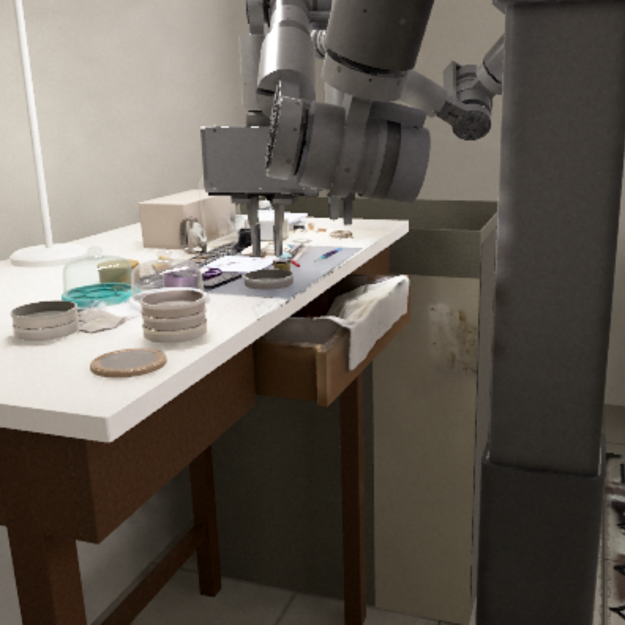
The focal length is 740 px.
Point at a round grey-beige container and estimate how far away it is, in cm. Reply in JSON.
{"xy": [175, 299], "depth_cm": 82.5}
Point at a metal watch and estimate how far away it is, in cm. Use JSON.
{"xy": [196, 229], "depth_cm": 120.4}
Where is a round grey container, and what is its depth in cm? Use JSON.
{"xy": [46, 319], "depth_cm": 78.3}
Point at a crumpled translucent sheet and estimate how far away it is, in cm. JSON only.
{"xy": [93, 324], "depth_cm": 82.2}
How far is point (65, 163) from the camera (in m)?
1.597
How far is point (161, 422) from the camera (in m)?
0.745
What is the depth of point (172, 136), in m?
1.991
